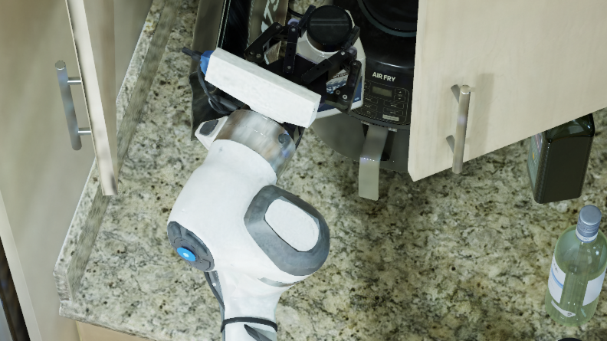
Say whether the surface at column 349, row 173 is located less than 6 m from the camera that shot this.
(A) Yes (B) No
A
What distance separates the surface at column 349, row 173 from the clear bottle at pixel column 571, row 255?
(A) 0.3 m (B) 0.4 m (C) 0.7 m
B
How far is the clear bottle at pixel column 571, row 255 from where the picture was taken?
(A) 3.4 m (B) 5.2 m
A
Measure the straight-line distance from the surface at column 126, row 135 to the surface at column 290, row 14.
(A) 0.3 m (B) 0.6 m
A
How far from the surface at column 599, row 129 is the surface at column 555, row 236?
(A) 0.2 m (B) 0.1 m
A
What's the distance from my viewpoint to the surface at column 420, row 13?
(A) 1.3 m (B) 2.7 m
B
